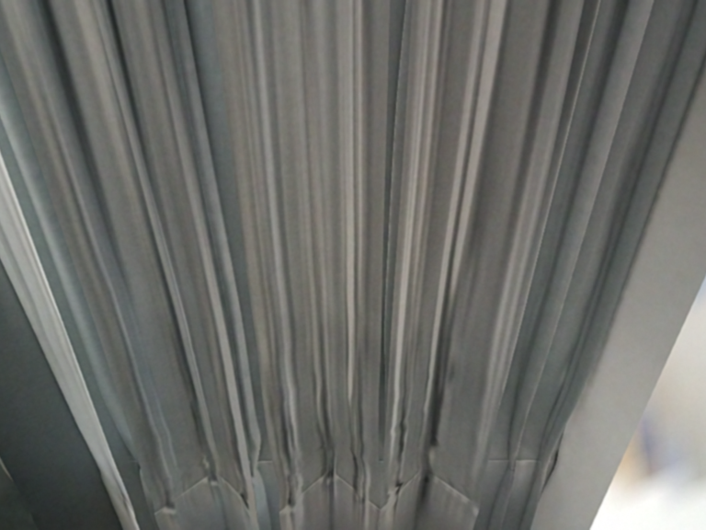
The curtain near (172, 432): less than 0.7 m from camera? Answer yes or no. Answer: No
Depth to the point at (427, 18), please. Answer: 0.9 m
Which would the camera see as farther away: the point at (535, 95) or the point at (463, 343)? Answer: The point at (463, 343)
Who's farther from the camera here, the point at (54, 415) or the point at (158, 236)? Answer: The point at (54, 415)
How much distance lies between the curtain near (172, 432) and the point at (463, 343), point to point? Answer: 0.9 m
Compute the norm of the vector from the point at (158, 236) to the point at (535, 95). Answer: 0.9 m
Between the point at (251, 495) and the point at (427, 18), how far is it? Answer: 1.4 m
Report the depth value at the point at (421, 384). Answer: 1.4 m
